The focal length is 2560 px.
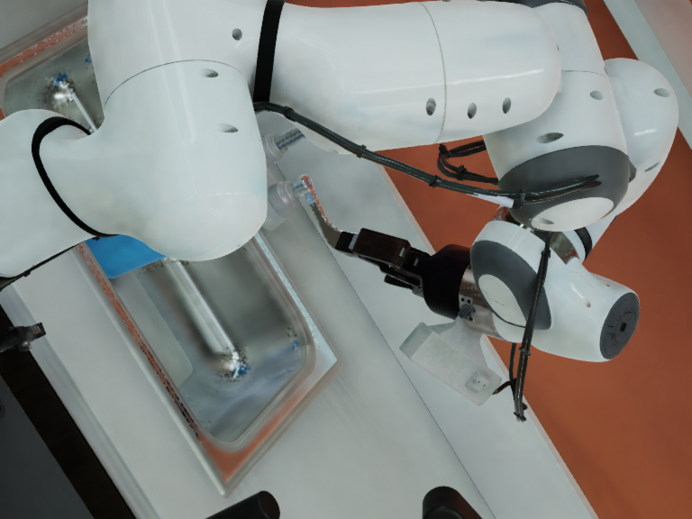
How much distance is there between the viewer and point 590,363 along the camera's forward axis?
2.856 m

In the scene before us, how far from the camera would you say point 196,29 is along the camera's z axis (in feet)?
6.203

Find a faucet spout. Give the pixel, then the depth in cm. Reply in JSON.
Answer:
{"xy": [292, 134], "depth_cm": 275.7}

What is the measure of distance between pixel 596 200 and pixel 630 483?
0.925 meters

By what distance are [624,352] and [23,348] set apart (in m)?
0.821

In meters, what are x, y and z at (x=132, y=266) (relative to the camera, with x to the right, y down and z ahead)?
(-0.223, 0.007, 2.677)

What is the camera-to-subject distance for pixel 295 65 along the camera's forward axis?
1.913 metres

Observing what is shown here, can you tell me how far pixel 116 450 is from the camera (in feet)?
7.722

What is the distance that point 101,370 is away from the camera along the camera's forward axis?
2389 millimetres

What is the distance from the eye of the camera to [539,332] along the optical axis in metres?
2.472

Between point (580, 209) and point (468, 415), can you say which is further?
point (468, 415)

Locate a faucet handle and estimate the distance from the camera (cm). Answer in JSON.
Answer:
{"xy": [332, 238], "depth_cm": 276.8}

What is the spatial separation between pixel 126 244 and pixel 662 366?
0.618m

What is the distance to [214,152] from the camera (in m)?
1.844

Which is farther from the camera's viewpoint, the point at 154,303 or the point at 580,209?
the point at 154,303

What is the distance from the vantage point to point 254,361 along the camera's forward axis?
2.775 metres

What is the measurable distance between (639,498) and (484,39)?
42.47 inches

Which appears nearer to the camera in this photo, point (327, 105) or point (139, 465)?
point (327, 105)

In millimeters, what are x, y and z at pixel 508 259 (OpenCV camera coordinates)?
(152, 0, 2398)
